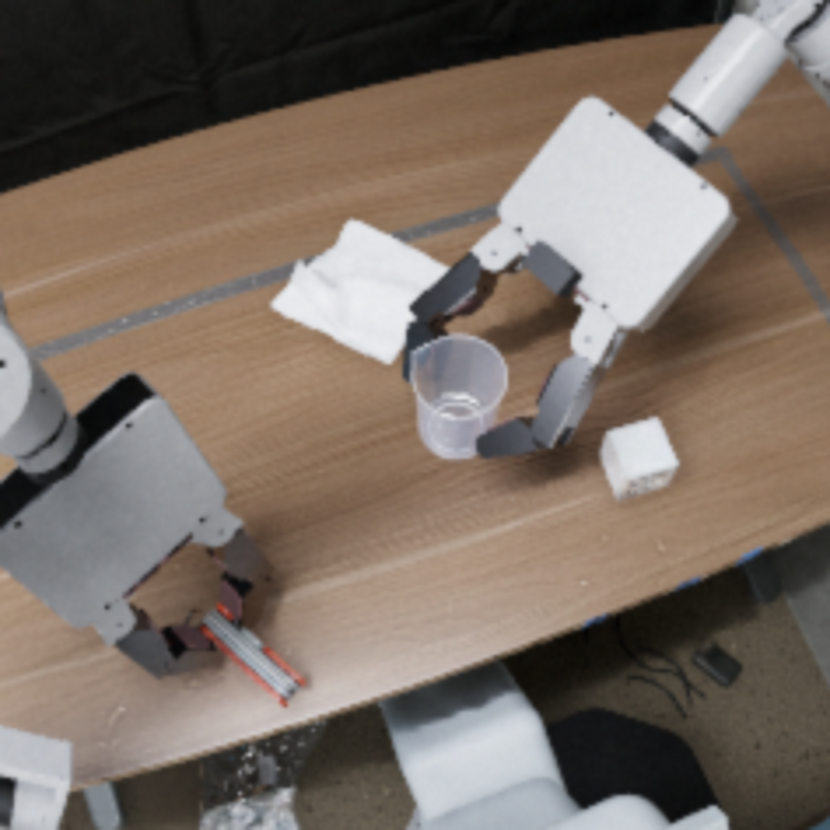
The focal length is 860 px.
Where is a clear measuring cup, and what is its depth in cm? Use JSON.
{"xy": [457, 390], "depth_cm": 76.9}
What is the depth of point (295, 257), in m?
0.933
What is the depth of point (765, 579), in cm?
171.6
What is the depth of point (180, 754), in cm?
67.1
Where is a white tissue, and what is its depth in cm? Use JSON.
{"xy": [337, 285], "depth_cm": 90.8}
